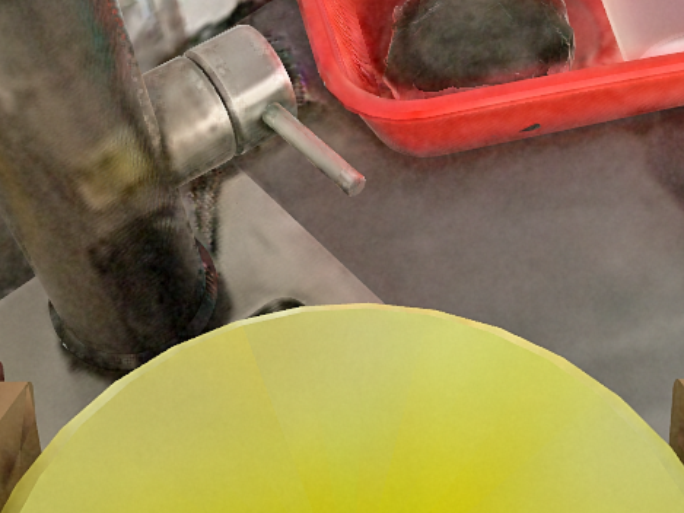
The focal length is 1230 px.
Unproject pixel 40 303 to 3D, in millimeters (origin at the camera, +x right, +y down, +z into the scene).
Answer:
(-115, 18, 468)

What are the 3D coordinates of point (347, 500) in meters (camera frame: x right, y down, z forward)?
(0.000, 0.011, 0.055)

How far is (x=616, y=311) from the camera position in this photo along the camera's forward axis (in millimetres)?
449

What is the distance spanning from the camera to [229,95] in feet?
1.285

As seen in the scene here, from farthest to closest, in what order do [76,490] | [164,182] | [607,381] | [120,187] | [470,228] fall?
[470,228] → [607,381] → [164,182] → [120,187] → [76,490]

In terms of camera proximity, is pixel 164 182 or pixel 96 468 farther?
pixel 164 182

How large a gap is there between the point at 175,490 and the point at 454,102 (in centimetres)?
39.4

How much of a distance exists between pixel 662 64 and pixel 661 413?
0.124 meters

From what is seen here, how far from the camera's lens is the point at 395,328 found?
0.198ft

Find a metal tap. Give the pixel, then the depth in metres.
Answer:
(85,182), 0.352 metres

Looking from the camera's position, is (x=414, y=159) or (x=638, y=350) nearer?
(x=638, y=350)

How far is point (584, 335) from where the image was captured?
1.457ft

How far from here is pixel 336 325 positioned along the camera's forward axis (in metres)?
0.060

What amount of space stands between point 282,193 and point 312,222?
20 millimetres

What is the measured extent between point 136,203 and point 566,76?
0.544 ft

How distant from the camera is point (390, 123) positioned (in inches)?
18.12

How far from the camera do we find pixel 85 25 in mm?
310

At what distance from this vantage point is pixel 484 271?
1.520ft
